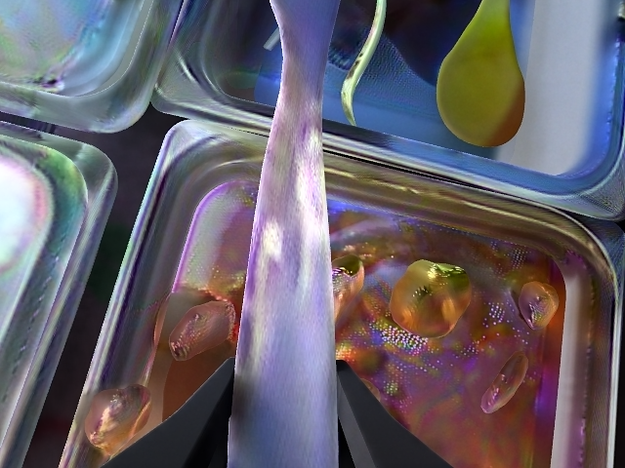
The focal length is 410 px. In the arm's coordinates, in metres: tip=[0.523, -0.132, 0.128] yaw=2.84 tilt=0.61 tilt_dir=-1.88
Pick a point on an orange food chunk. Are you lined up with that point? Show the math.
Orange food chunk: at (435, 299)
Going straight down, the gripper lands at: (287, 349)
Gap right in the picture ≈ 0.076 m
Gap up in the picture ≈ 0.026 m
Picture right, in the arm's axes = (cos(yaw), sin(yaw)) = (cos(2.84), sin(2.84)) = (-0.955, 0.297)
Picture up, in the arm's axes = (-sin(yaw), cos(yaw)) = (-0.297, -0.955)
Move = gap right × picture right + gap up × picture up = 0.076 × (-0.955, 0.297) + 0.026 × (-0.297, -0.955) = (-0.080, -0.002) m
Target = tip + move = (0.523, -0.132) + (-0.080, -0.002) = (0.443, -0.134) m
Distance to move = √((-0.080)² + (-0.002)²) = 0.080 m
Lined up (within 0.02 m)? 0.080 ≥ 0.02, so no
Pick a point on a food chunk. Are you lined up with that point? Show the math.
Food chunk: at (538, 313)
Going straight down, the gripper lands at: (287, 349)
Gap right in the picture ≈ 0.138 m
Gap up in the picture ≈ 0.021 m
Picture right, in the arm's axes = (cos(yaw), sin(yaw)) = (cos(2.84), sin(2.84)) = (-0.955, 0.297)
Picture up, in the arm's axes = (-sin(yaw), cos(yaw)) = (-0.297, -0.955)
Move = gap right × picture right + gap up × picture up = 0.138 × (-0.955, 0.297) + 0.021 × (-0.297, -0.955) = (-0.138, 0.021) m
Target = tip + move = (0.523, -0.132) + (-0.138, 0.021) = (0.385, -0.111) m
Distance to move = √((-0.138)² + 0.021²) = 0.140 m
Lined up (within 0.02 m)? 0.140 ≥ 0.02, so no
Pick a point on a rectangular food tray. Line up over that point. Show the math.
Rectangular food tray: at (78, 267)
Going straight down, the gripper lands at: (287, 349)
Gap right in the picture ≈ -0.100 m
Gap up in the picture ≈ 0.037 m
Picture right, in the arm's axes = (cos(yaw), sin(yaw)) = (cos(2.84), sin(2.84)) = (-0.955, 0.297)
Picture up, in the arm's axes = (-sin(yaw), cos(yaw)) = (-0.297, -0.955)
Move = gap right × picture right + gap up × picture up = -0.100 × (-0.955, 0.297) + 0.037 × (-0.297, -0.955) = (0.085, -0.065) m
Target = tip + move = (0.523, -0.132) + (0.085, -0.065) = (0.608, -0.197) m
Distance to move = √(0.085² + (-0.065)²) = 0.107 m
Lined up before the move (within 0.02 m)? 0.107 ≥ 0.02, so no
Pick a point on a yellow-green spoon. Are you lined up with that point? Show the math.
Yellow-green spoon: at (477, 96)
Going straight down, the gripper lands at: (287, 349)
Gap right in the picture ≈ 0.129 m
Gap up in the picture ≈ 0.172 m
Picture right, in the arm's axes = (cos(yaw), sin(yaw)) = (cos(2.84), sin(2.84)) = (-0.955, 0.297)
Picture up, in the arm's axes = (-sin(yaw), cos(yaw)) = (-0.297, -0.955)
Move = gap right × picture right + gap up × picture up = 0.129 × (-0.955, 0.297) + 0.172 × (-0.297, -0.955) = (-0.174, -0.126) m
Target = tip + move = (0.523, -0.132) + (-0.174, -0.126) = (0.349, -0.258) m
Distance to move = √((-0.174)² + (-0.126)²) = 0.215 m
Lined up (within 0.02 m)? 0.215 ≥ 0.02, so no
